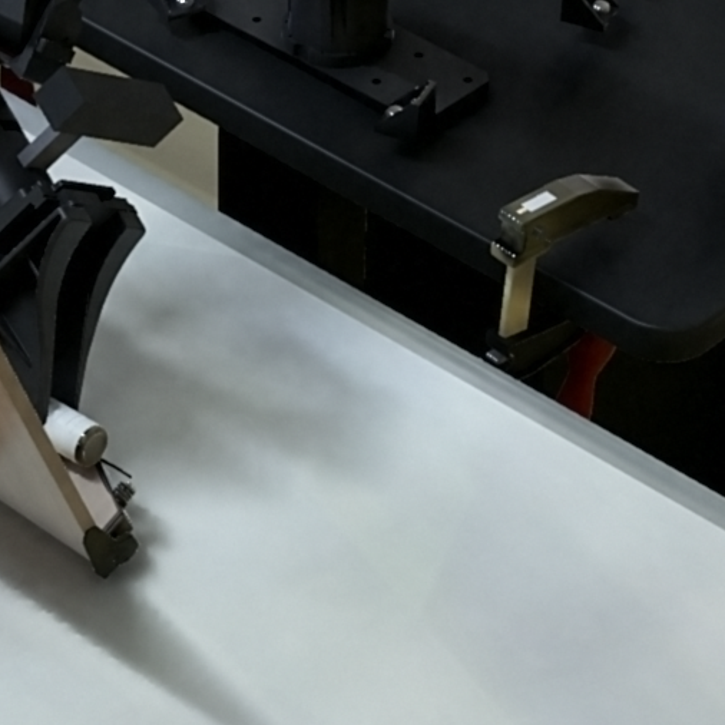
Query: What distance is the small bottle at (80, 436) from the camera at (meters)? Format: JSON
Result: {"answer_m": 2.16}
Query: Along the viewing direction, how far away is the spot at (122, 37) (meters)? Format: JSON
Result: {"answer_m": 2.54}
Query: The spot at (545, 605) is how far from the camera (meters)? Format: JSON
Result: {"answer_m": 2.15}
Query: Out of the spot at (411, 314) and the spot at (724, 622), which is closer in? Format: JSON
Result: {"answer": "spot at (724, 622)"}
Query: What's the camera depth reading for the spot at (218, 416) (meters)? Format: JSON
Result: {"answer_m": 2.27}
